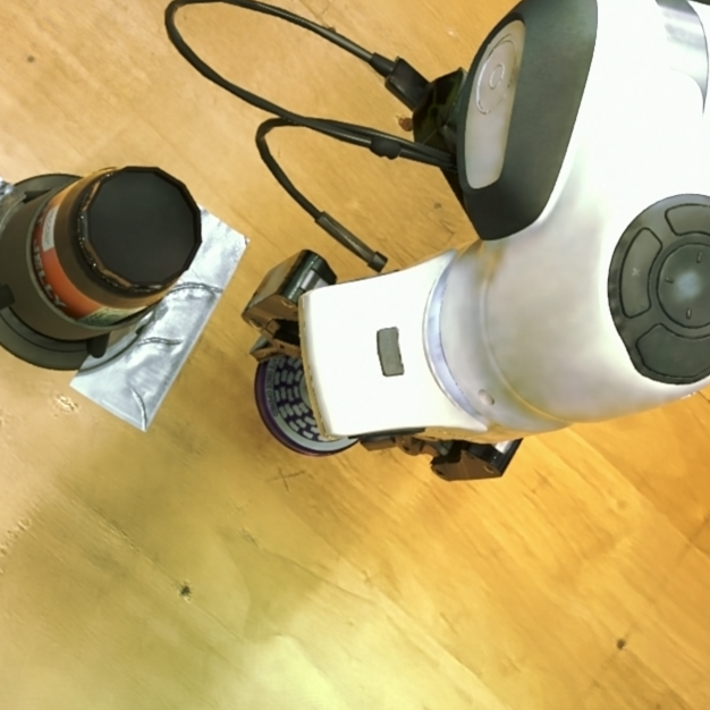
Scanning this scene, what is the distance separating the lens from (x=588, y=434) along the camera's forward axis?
4.714 feet

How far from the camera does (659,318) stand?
2.989ft

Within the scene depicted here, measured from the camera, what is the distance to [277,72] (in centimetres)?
138.7

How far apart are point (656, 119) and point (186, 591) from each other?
48.4cm

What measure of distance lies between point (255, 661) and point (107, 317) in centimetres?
21.7

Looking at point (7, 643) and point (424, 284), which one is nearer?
point (424, 284)

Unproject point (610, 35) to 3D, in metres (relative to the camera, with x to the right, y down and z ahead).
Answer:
(0.099, -0.123, 0.954)

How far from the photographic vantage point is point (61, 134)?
1330mm

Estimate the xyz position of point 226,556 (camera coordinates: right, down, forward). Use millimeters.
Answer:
(-70, 109, 1335)

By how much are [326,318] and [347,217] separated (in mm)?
377

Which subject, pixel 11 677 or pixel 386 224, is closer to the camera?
pixel 11 677

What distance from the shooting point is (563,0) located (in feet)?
3.167

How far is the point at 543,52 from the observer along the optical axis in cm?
95.6

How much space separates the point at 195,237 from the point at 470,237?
0.256 meters

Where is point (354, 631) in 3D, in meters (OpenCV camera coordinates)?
(0.000, 0.152, 1.360)

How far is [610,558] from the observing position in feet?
4.697

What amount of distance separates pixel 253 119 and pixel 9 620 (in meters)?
0.311

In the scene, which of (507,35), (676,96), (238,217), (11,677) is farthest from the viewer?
(238,217)

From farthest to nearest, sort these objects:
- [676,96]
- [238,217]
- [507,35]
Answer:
[238,217]
[507,35]
[676,96]

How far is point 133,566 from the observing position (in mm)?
1313

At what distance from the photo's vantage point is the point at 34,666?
1.283 meters

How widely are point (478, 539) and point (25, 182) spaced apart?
1.068 ft

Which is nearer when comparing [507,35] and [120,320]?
[507,35]
